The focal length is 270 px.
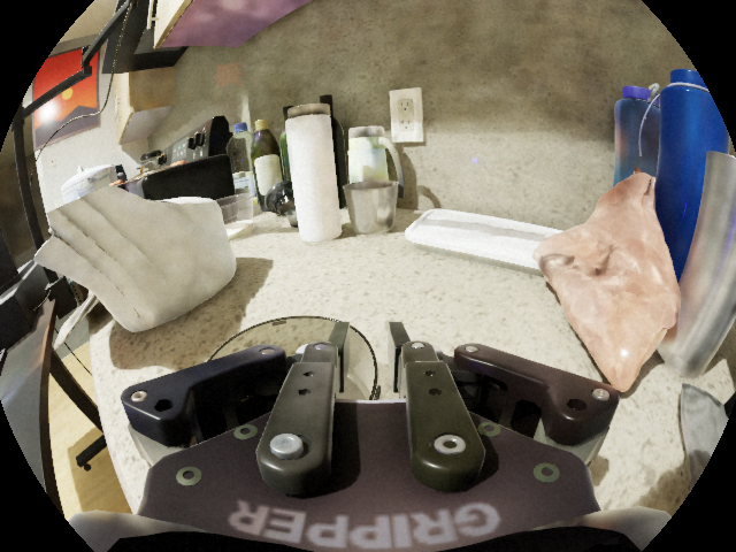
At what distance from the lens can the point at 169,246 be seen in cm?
22.8

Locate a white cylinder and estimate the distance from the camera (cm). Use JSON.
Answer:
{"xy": [301, 148], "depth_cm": 35.6}

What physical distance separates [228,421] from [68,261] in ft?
0.88

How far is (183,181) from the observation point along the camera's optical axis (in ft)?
1.58

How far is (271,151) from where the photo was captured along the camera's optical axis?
23.55 inches

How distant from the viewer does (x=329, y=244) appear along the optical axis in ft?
1.36

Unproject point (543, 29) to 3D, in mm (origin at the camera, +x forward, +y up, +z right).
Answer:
(242, 419, 298)

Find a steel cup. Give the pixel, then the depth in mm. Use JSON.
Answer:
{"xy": [366, 220], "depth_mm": 420}

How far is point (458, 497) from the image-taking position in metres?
0.03

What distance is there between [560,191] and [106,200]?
61.8 centimetres

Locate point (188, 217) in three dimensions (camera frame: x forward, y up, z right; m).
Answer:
(0.255, 0.067, -0.207)

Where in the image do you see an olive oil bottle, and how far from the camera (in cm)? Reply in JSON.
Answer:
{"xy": [271, 160], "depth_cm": 60.7}

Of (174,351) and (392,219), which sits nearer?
(174,351)

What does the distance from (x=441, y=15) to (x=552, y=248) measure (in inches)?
18.79

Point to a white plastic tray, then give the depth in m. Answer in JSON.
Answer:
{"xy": [497, 232], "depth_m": 0.362}

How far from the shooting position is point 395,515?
0.090 feet

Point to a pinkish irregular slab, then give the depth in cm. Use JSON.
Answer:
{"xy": [598, 269], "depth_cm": 18.0}

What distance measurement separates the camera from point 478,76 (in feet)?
1.17

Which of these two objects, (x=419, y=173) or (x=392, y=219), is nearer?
(x=392, y=219)

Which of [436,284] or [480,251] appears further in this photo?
[480,251]

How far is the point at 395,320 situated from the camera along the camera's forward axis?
0.778ft

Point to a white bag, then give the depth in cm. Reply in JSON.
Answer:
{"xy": [122, 252], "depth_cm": 18.2}

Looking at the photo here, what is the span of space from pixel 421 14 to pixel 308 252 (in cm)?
52.0
